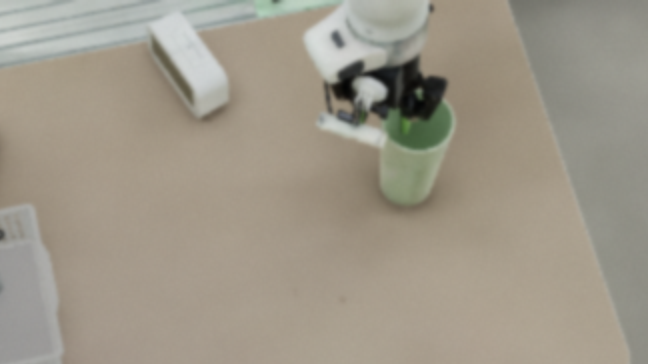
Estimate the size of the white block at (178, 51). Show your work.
Real span ≈ 14.1 cm
Endpoints: (156, 20), (218, 105)
Span in pixels = sqrt((218 - 156)^2 + (105 - 20)^2) = 105 px
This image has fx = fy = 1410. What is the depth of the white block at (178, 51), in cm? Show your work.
Depth = focal length * real span / span in pixels = 1410 * 14.1 / 105 = 189.3 cm
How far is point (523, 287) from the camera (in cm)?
175.0
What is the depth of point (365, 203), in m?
1.81
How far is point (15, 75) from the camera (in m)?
1.92
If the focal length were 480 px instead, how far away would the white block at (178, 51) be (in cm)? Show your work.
Depth = focal length * real span / span in pixels = 480 * 14.1 / 105 = 64.5 cm
